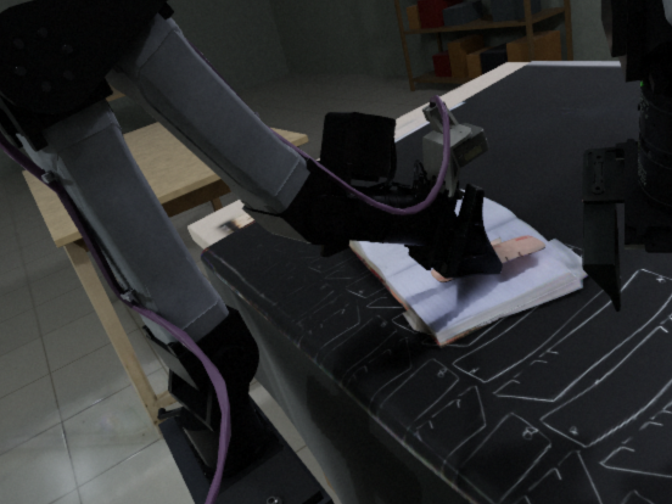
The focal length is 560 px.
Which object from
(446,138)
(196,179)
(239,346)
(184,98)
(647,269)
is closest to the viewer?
(184,98)

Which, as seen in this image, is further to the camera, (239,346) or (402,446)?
(402,446)

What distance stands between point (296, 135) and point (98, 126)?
1489mm

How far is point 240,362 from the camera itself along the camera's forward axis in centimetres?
47.1

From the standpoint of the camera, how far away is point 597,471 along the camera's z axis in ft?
1.421

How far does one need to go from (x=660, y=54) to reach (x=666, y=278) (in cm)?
38.2

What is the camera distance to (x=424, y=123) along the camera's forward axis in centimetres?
127.7

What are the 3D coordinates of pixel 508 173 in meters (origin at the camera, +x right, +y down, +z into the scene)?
(0.282, -0.129, 0.925)

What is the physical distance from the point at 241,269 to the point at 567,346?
1.763ft

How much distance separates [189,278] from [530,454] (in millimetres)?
313

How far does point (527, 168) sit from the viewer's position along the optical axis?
91.8 cm

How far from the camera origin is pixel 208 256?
101.8 centimetres

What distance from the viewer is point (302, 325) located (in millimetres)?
729

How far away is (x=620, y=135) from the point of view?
3.007 feet

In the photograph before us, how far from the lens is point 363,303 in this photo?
72.9 cm

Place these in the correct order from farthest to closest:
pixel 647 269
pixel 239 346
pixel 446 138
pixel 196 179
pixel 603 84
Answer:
pixel 196 179 > pixel 603 84 > pixel 647 269 > pixel 446 138 > pixel 239 346

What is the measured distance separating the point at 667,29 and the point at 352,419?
0.491m

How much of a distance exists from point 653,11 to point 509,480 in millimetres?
352

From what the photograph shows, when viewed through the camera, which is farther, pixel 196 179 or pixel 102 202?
pixel 196 179

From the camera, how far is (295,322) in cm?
74.2

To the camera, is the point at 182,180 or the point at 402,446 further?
the point at 182,180

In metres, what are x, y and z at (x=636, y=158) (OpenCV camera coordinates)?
(0.213, -0.066, 0.400)

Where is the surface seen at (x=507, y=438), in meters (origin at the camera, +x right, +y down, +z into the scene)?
(0.147, 0.161, 0.484)
